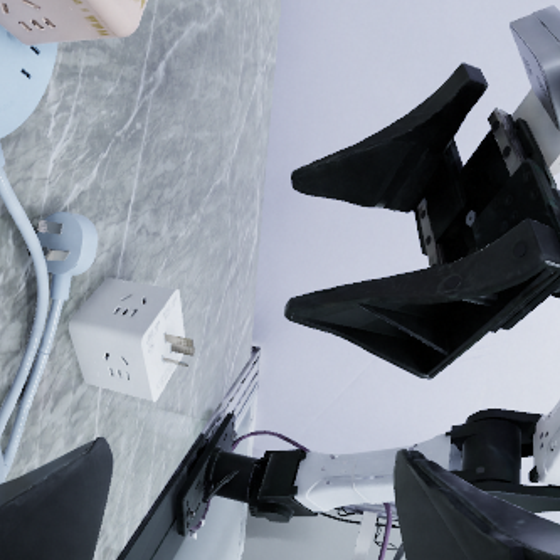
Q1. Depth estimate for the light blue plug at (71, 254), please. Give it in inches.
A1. Depth: 10.5 in.

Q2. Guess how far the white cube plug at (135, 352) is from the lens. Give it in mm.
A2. 312 mm, roughly.

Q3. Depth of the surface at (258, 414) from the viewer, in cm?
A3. Depth: 96.6 cm.

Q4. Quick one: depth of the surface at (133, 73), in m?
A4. I'd say 0.344 m.

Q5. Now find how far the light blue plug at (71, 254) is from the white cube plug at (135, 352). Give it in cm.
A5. Around 7.8 cm, point to point.

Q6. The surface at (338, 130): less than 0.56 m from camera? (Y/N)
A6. N

